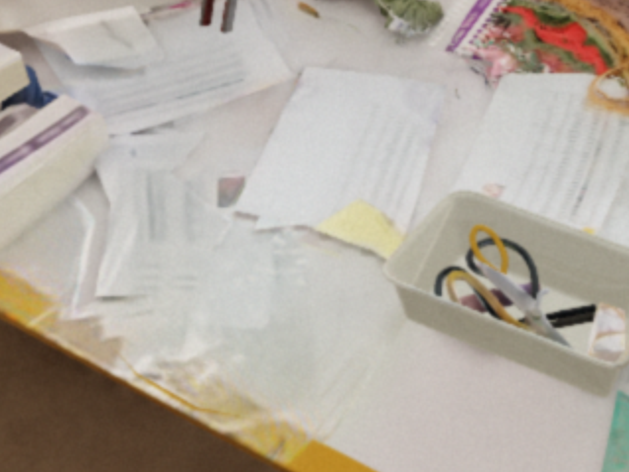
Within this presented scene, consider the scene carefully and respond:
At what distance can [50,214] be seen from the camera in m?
1.819

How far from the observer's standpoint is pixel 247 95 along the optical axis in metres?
1.934

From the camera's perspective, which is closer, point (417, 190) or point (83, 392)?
point (417, 190)

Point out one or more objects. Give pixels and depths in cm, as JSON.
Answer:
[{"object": "thread card", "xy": [466, 30], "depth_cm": 197.8}, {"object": "clear plastic bags", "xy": [277, 322], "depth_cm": 166.5}, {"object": "folded paper", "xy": [115, 28], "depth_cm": 201.6}]

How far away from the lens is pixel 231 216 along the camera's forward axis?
1787mm

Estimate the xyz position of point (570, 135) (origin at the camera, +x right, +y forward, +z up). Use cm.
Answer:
(34.4, 181.2, 13.5)

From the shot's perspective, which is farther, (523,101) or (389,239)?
(523,101)

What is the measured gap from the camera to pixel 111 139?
1.876m

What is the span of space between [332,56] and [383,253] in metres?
0.392

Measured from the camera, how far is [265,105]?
191.7cm

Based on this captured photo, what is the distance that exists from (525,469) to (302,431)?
0.838ft

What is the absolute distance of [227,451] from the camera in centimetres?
231.9

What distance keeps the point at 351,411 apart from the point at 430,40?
0.644m

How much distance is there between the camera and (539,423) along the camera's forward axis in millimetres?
1540

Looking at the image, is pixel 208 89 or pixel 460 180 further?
pixel 208 89

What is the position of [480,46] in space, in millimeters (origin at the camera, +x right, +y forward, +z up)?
(238, 1945, 272)

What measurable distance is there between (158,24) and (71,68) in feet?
0.488

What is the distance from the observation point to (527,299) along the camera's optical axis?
5.268ft
